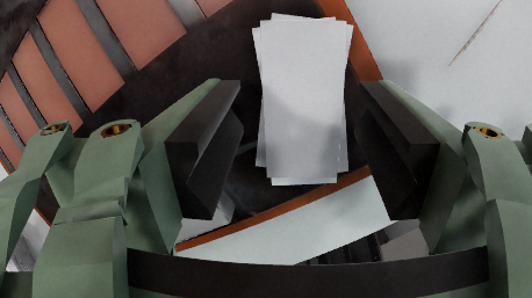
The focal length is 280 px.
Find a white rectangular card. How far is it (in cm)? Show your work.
Pixel: (297, 111)
Edge pixels: (262, 98), (343, 98)
Span in pixels = 343 − 262 = 81 px
Real span ≈ 3.5 cm
Distance = focal length × real span ÷ span in pixels = 280 × 3.5 ÷ 81 = 12.1 cm
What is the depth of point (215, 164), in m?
0.07
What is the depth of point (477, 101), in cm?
14.1
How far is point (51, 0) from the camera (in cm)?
11.0
